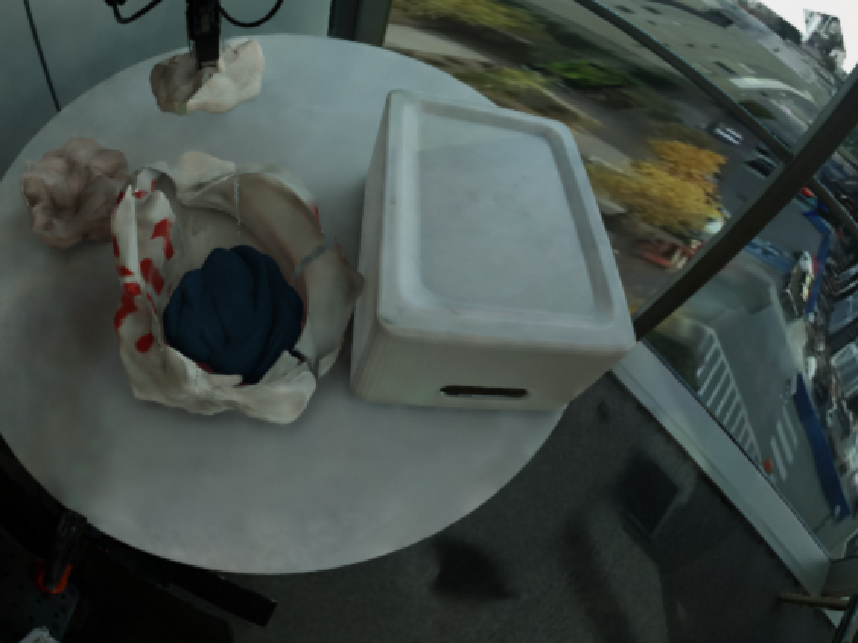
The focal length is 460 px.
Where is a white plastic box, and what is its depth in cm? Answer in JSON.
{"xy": [454, 271], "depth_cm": 43.8}
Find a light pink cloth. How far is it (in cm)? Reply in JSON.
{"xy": [78, 171], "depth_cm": 53.0}
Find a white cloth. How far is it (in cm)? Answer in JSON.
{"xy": [183, 90], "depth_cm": 47.4}
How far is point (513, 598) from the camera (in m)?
0.999
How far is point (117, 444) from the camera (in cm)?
41.4
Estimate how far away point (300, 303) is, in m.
0.499
